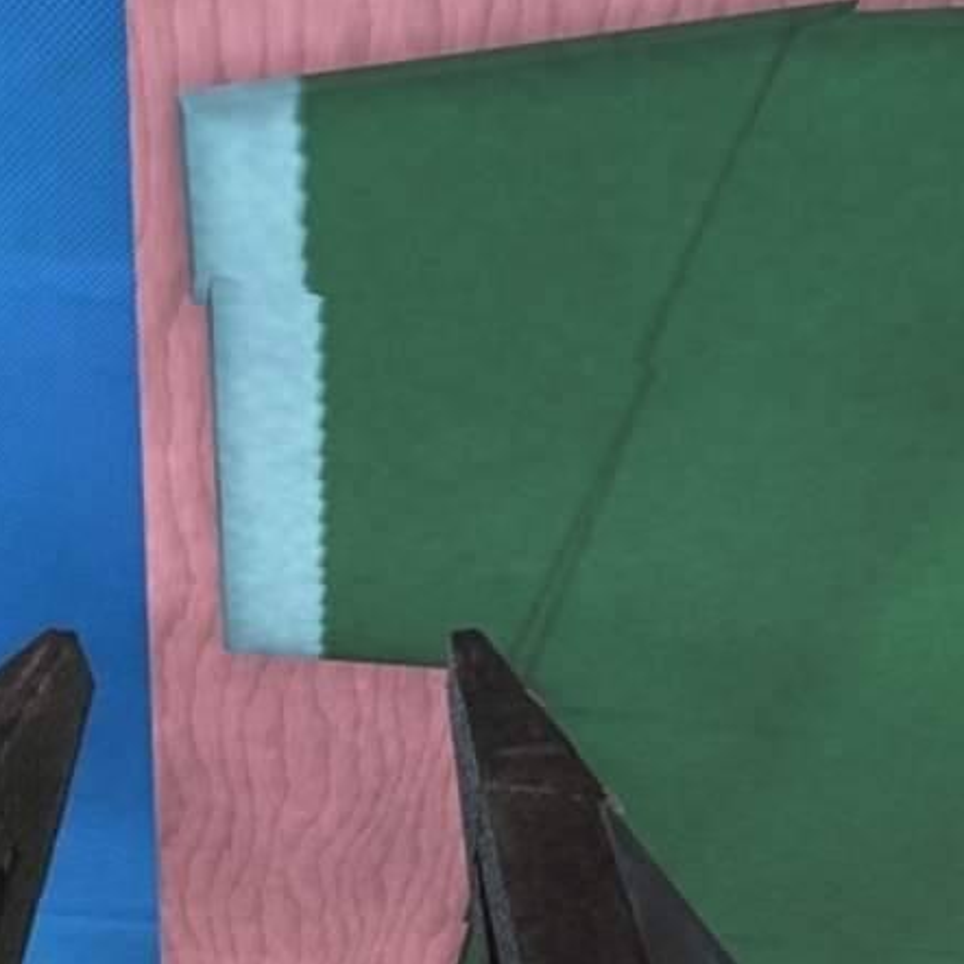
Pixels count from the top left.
> Within 5 cm, is the end effector aimed at the spot at (784, 374)? Write 1 for yes and 0 for no.
0
> Compared with the jaws, is the spot at (875, 718) on the left or the right?
Right, that's it.
> Say how far the tool tip is from the spot at (729, 766). I need it in centimeters.
Roughly 11.8 cm.
